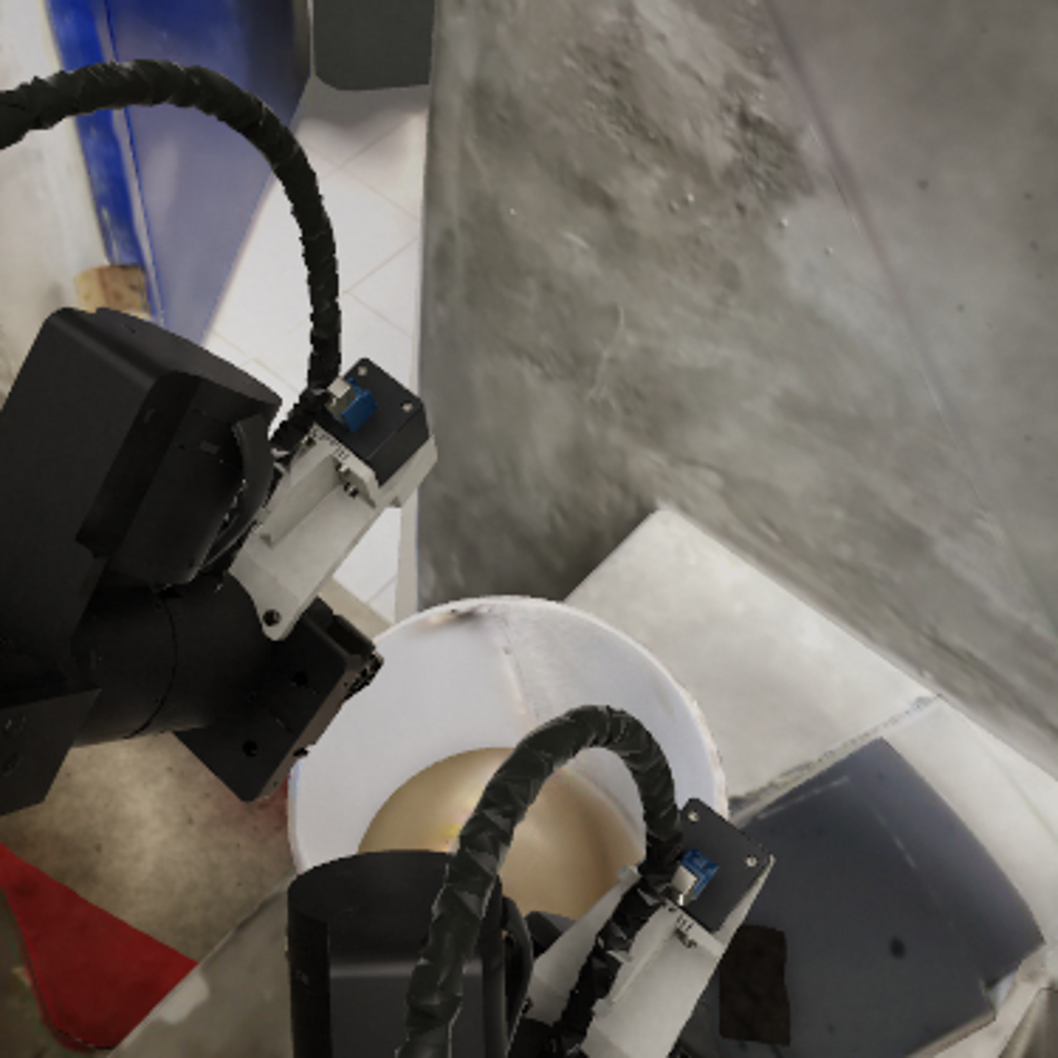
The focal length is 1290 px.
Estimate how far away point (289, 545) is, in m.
0.443
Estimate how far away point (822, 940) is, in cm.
69.7
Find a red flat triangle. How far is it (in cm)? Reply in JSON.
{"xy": [114, 963], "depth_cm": 147.1}
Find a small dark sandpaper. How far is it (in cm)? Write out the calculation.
Pixel: (768, 1014)
Opposite edges: (754, 925), (754, 1041)
Size in the image = 1041 - 925 = 116 px
Physical size ≈ 5.8 cm
Depth = focal length × physical size / size in the image = 1290 × 5.8 / 116 = 64.5 cm
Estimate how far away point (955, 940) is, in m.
0.700
